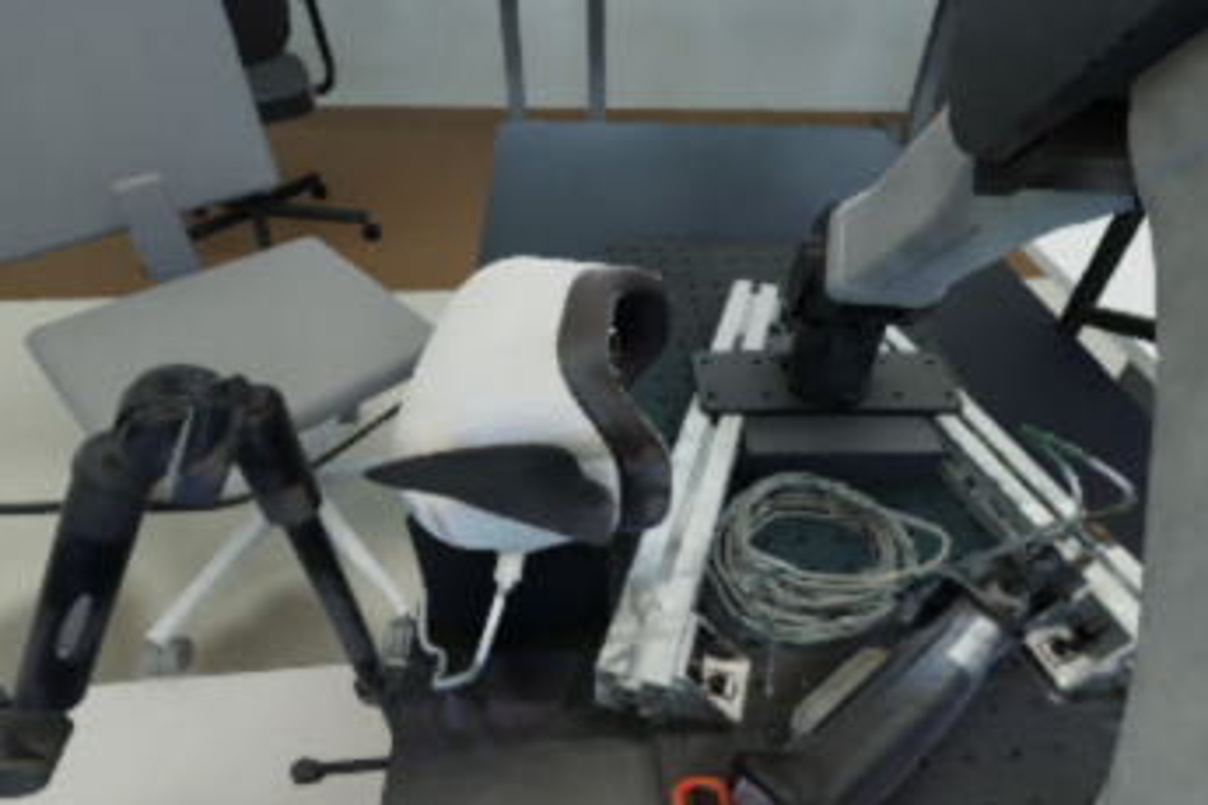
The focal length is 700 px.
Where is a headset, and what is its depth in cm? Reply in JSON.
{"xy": [530, 467], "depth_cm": 28.0}
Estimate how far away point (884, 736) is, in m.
0.337
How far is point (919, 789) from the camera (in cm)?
36.1
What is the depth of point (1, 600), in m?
1.237
